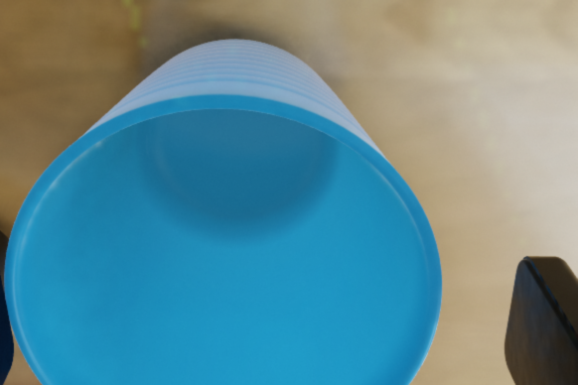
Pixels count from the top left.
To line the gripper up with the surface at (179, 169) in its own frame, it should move 22 mm left and 11 mm down.
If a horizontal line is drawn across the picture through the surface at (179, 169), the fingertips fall below it.
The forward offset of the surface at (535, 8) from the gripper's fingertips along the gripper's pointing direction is 76 mm.
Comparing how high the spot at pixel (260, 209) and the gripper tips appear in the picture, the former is higher.
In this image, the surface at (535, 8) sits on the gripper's right.
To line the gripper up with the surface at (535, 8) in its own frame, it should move 72 mm right and 32 mm up.
